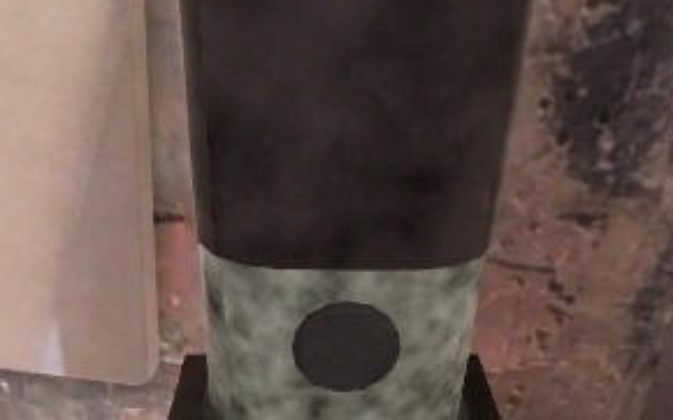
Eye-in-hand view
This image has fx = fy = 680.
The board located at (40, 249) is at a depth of 22.1 centimetres.
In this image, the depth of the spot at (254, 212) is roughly 11.1 centimetres.
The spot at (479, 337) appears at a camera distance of 24.7 centimetres.
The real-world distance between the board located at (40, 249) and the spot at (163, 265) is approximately 4.1 centimetres.
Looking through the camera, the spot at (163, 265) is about 24.1 centimetres away.
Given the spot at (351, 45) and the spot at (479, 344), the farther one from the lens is the spot at (479, 344).
